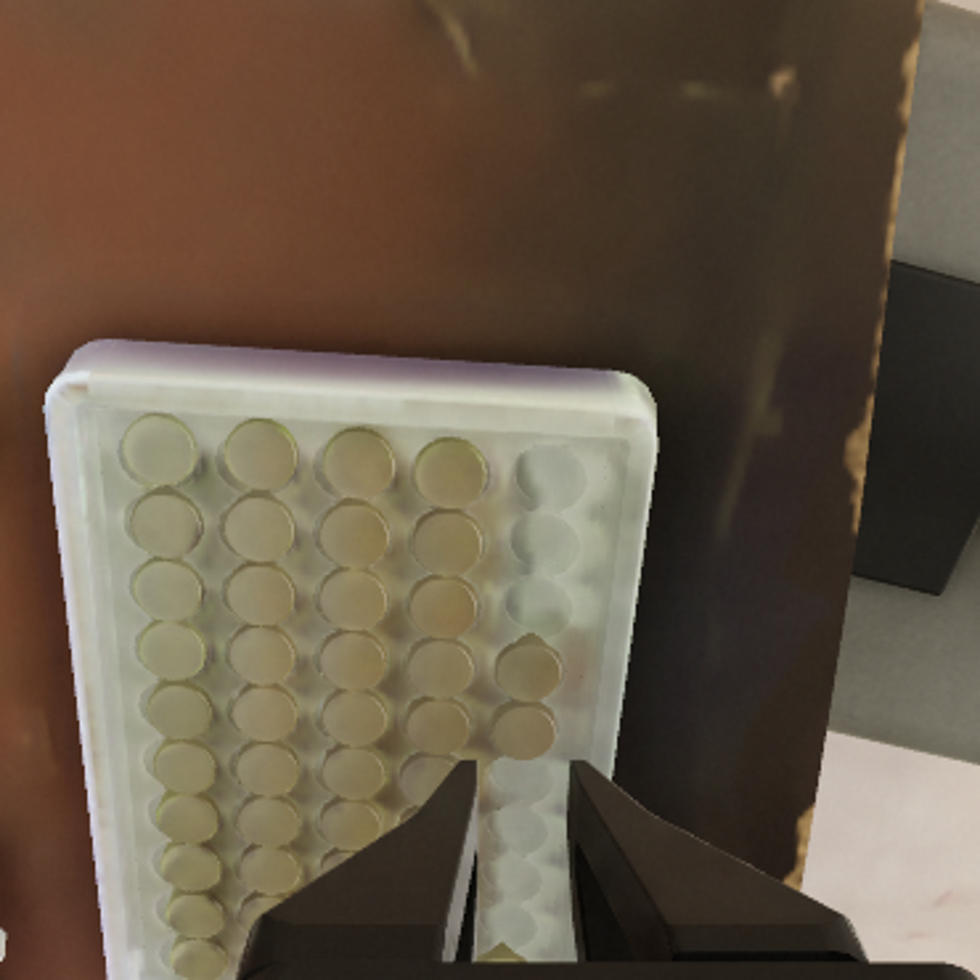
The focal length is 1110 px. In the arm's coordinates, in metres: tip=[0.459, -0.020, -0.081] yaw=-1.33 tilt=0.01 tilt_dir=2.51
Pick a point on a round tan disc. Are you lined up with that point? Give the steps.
Round tan disc: at (515, 737)
Going straight down, the gripper lands at: (520, 754)
Error right in the image ≈ -0.001 m
Error up in the image ≈ 0.003 m
Image right, in the arm's axes = (cos(yaw), sin(yaw)) = (cos(-1.33), sin(-1.33)) = (0.238, -0.971)
Image up, in the arm's axes = (-sin(yaw), cos(yaw)) = (0.971, 0.238)
Move = error right × image right + error up × image up = -0.001 × (0.238, -0.971) + 0.003 × (0.971, 0.238) = (0.003, 0.002) m
Target = tip + move = (0.459, -0.020) + (0.003, 0.002) = (0.462, -0.018) m
Length of the move = √(0.003² + 0.002²) = 0.004 m
Lined up (within 0.02 m)? 0.004 < 0.02, so yes
